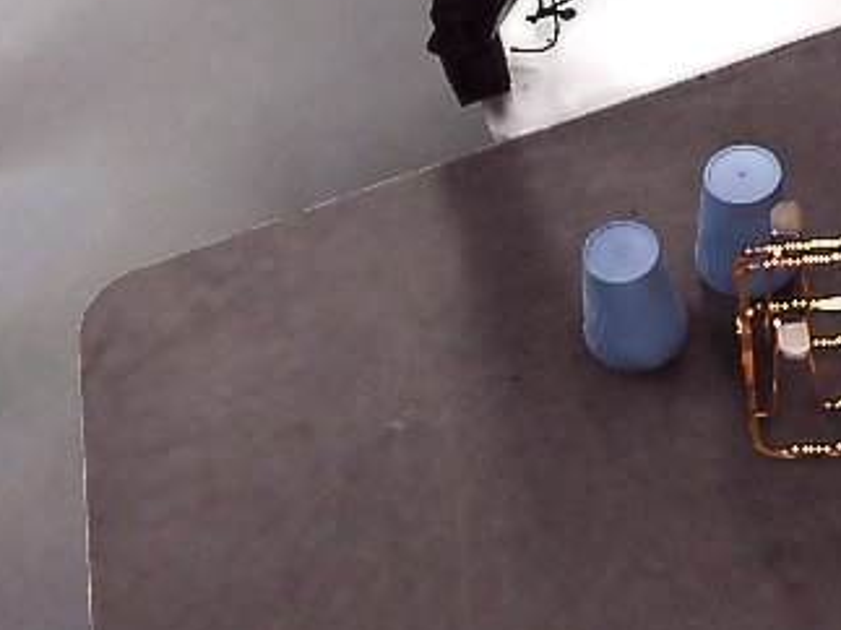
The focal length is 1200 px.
Looking at the picture, what's the actual width of the blue cup located at (626, 279)?
7.4 cm

please estimate depth for the blue cup located at (626, 279)
87.7 cm

